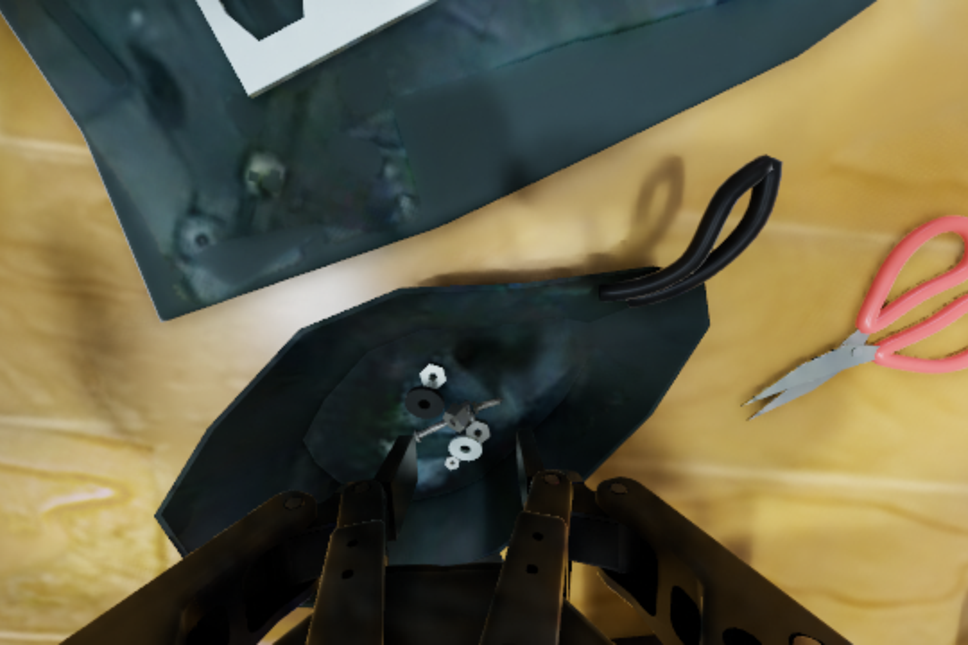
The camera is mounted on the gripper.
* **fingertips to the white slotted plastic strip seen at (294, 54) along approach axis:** 3 cm
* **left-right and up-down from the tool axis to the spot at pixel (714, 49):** right 12 cm, then up 19 cm
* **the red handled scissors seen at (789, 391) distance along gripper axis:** 6 cm
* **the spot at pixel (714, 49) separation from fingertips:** 22 cm
